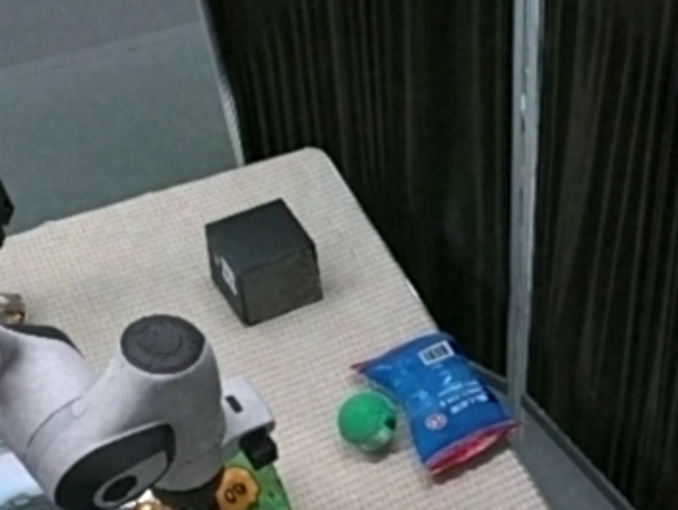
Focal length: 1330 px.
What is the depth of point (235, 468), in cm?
139.4
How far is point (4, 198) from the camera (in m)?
1.458
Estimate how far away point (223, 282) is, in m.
1.650
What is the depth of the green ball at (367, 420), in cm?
148.5
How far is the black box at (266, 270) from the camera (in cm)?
165.4
